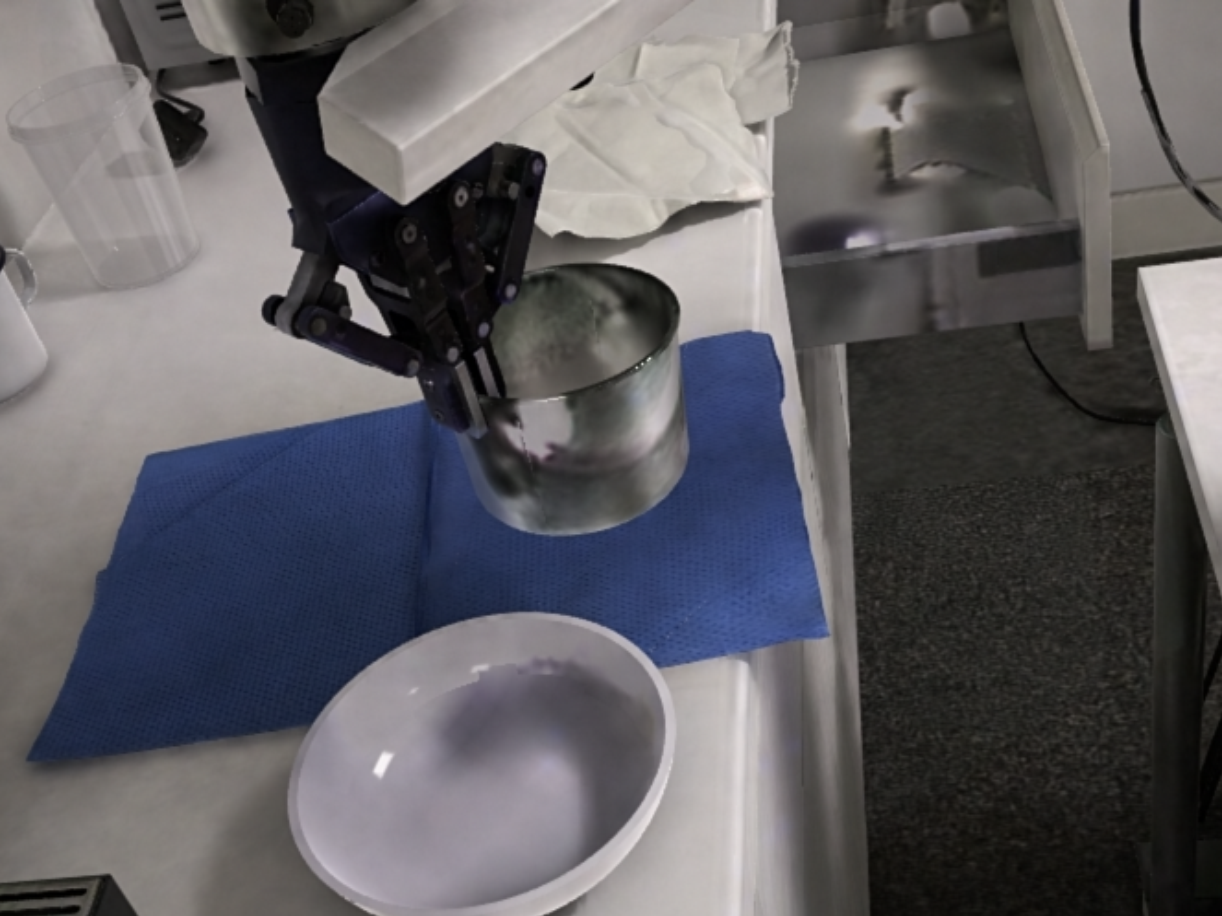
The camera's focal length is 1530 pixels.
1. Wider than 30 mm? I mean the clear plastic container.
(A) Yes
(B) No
(A) Yes
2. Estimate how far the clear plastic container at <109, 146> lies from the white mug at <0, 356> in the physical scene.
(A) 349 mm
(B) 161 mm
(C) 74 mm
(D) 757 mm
(B) 161 mm
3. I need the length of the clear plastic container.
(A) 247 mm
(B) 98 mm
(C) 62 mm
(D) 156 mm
(D) 156 mm
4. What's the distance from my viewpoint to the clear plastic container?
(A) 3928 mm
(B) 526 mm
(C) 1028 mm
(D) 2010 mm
(C) 1028 mm
